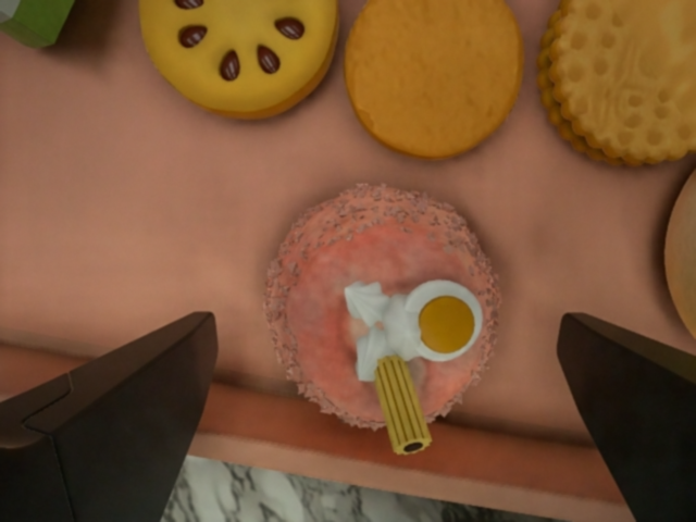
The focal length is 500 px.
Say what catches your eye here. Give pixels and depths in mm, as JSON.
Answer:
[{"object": "orange cookie", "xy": [412, 75], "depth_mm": 117}, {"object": "pink cupcake", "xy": [382, 286], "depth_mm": 99}]

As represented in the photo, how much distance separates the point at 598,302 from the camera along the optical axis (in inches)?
5.15

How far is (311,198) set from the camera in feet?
0.420

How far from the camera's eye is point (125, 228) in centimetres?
12.9

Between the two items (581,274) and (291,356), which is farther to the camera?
(581,274)

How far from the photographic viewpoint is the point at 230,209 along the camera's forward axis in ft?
0.421

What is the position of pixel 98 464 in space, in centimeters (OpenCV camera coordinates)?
(-3.3, 2.7, 6.6)

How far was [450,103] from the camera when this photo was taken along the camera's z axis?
4.63 inches

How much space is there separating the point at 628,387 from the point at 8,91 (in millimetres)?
152

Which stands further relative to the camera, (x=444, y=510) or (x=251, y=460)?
(x=444, y=510)

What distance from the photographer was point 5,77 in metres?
0.125

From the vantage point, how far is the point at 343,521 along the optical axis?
6.25 inches

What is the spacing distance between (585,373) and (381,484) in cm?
5.1

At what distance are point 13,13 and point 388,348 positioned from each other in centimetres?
9.9

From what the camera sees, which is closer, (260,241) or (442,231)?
(442,231)

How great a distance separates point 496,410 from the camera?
13.4 cm

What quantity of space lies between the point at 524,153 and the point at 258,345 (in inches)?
3.32

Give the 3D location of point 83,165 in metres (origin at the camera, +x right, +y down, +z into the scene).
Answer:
(-0.067, -0.024, 0.127)
